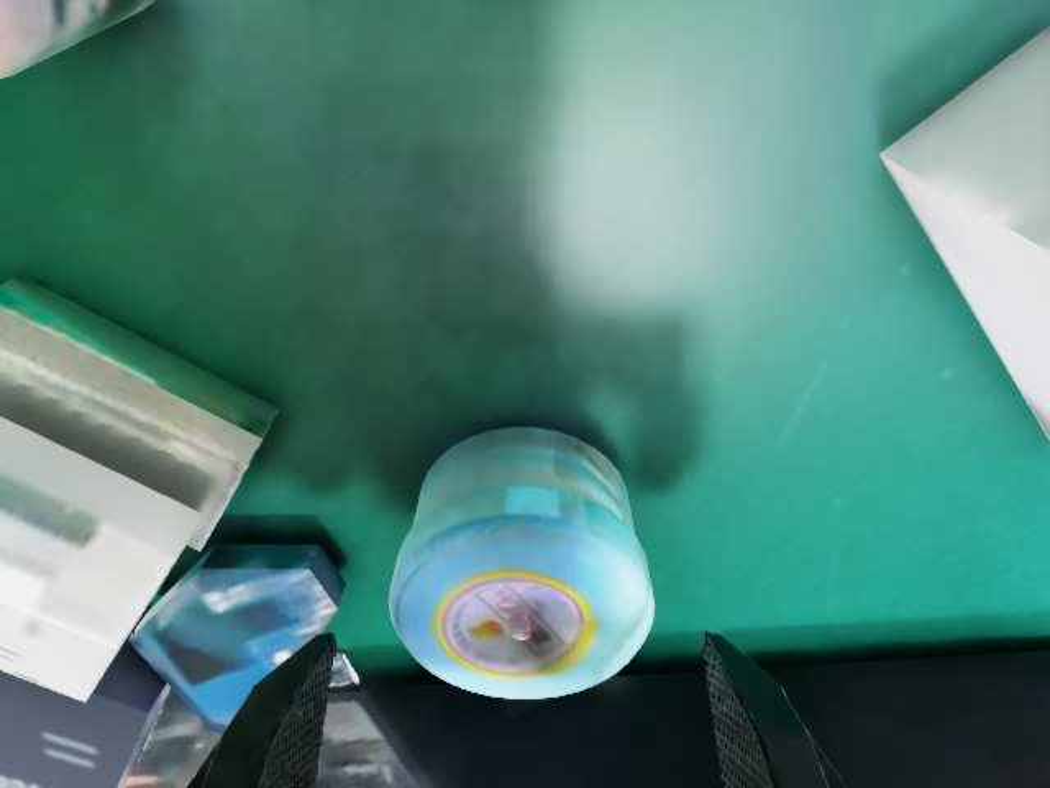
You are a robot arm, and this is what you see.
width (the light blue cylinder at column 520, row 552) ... 48 mm.
